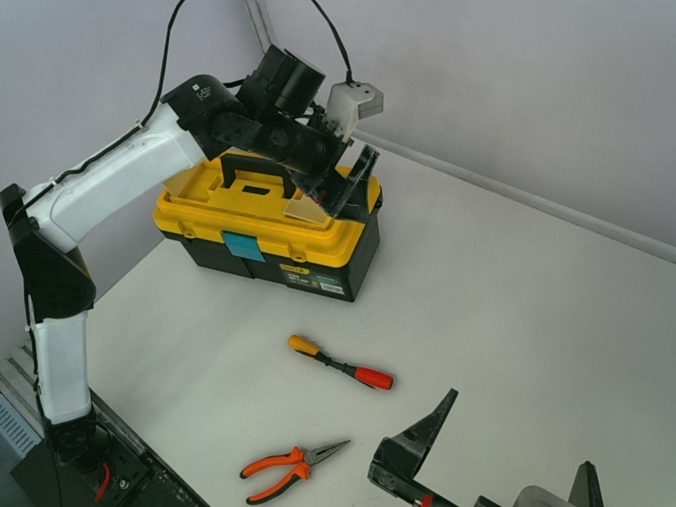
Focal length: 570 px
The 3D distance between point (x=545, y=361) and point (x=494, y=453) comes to 158 mm.
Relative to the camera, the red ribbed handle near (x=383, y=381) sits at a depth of 846 mm.
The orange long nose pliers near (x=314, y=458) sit 804 mm from the camera.
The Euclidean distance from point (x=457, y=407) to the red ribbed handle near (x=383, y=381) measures 113 mm.
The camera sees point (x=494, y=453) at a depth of 774 mm.
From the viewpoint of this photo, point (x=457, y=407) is 822 mm away.
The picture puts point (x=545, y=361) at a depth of 837 mm.
